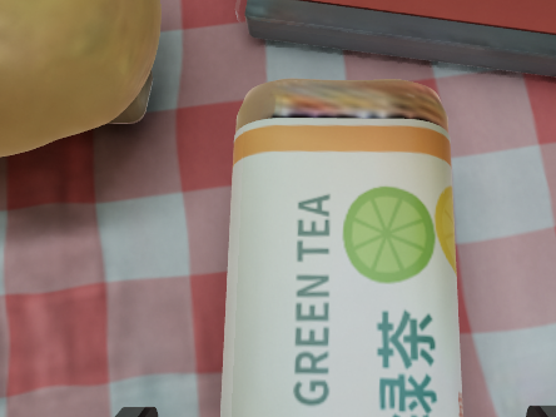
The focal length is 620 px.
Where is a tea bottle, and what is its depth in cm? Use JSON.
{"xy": [380, 304], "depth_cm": 14.5}
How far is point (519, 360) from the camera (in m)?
0.201
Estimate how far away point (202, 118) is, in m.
0.222
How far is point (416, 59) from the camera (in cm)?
22.9
